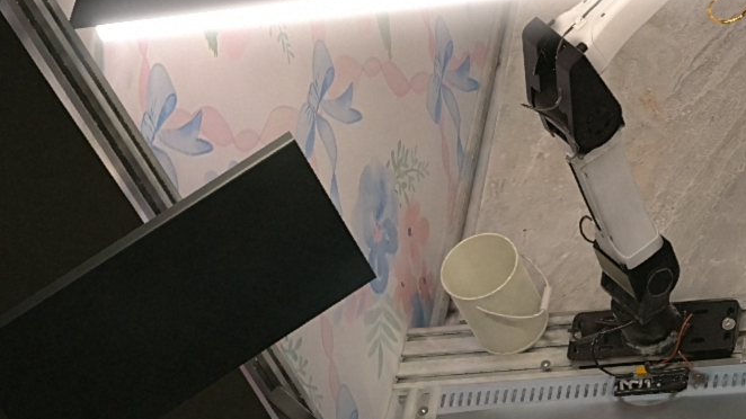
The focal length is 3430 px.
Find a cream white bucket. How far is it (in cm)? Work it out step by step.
Position in the image: (500, 290)
Opposite edges: (466, 238), (533, 344)
Size in the image = sqrt((533 - 466)^2 + (344 - 238)^2) = 125 px
Real size: about 14.5 cm
Depth = focal length * real size / size in the image = 3430 * 14.5 / 125 = 397.9 cm
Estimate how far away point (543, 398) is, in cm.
390.3
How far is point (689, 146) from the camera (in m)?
4.083
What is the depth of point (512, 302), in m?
3.907
